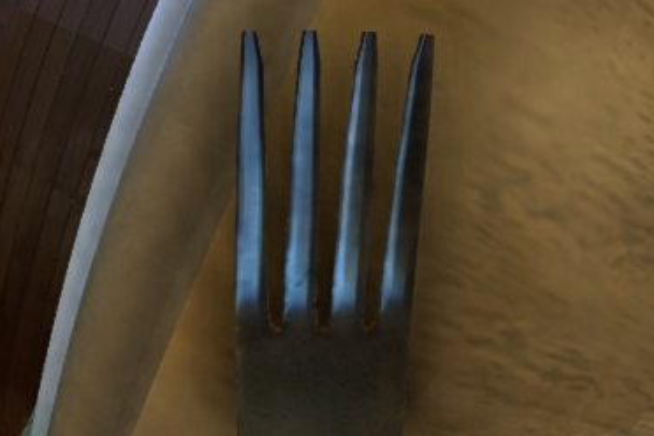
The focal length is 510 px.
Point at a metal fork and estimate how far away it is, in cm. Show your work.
Pixel: (317, 403)
Endpoints: (235, 359), (407, 367)
Span in pixels = √((407 − 235)² + (367 − 359)²) = 172 px
Actual span ≈ 2.6 cm
Depth = focal length × actual span / span in pixels = 510 × 2.6 / 172 = 7.7 cm
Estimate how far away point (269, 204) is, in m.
0.08
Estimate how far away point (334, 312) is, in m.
0.07
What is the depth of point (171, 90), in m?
0.08
